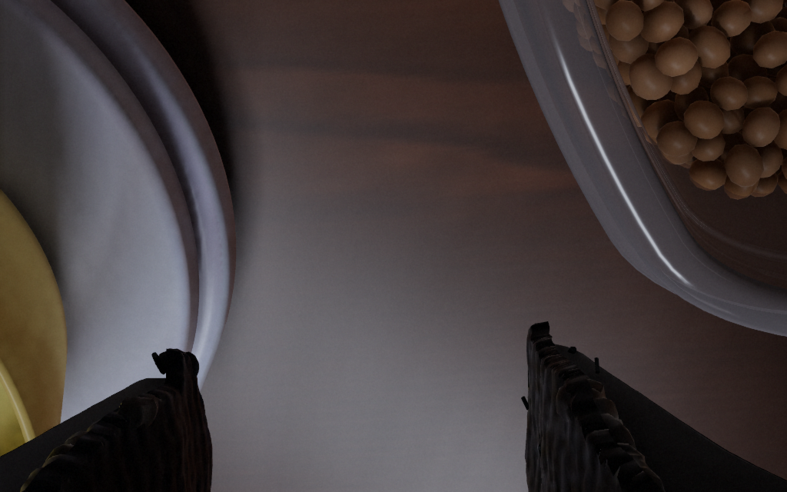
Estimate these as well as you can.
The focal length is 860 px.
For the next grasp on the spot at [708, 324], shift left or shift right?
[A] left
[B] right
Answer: B
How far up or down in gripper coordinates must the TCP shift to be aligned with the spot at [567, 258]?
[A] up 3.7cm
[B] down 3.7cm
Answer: B
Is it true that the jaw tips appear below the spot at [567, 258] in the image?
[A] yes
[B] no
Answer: A
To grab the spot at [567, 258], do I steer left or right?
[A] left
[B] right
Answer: B
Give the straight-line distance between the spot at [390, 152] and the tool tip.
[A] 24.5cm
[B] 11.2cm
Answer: B
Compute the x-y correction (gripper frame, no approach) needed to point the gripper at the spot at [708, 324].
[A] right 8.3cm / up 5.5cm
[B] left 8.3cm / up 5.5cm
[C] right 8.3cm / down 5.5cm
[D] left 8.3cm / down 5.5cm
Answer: C
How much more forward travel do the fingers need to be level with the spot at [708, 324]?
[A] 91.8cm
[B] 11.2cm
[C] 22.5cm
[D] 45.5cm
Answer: B
